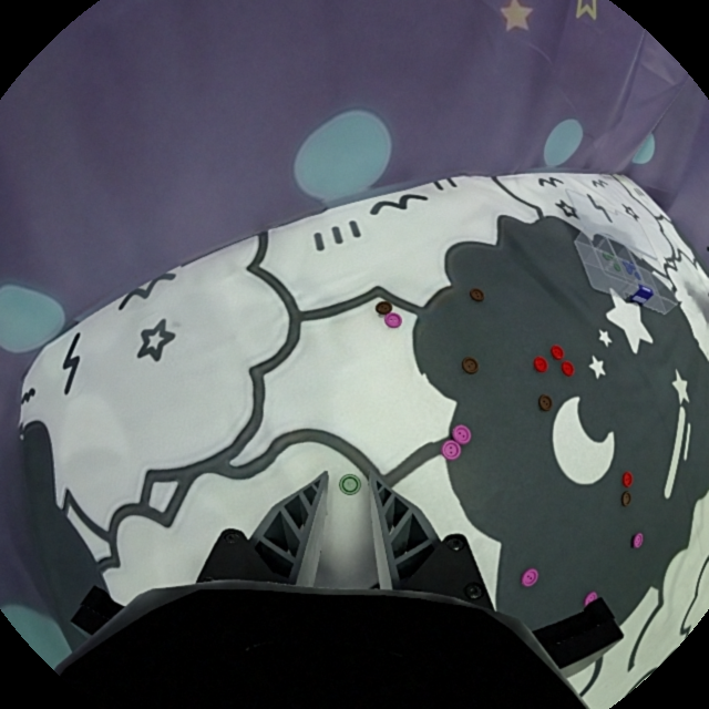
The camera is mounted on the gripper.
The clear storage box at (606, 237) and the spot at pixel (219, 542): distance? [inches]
About 14 inches.
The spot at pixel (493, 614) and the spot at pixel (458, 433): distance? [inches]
About 6 inches.
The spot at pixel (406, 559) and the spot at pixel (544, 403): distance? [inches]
About 6 inches.
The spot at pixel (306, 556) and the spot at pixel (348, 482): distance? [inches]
About 3 inches.
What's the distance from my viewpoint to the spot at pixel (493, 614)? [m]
About 0.01 meters.
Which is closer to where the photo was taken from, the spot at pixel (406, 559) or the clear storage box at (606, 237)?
The spot at pixel (406, 559).
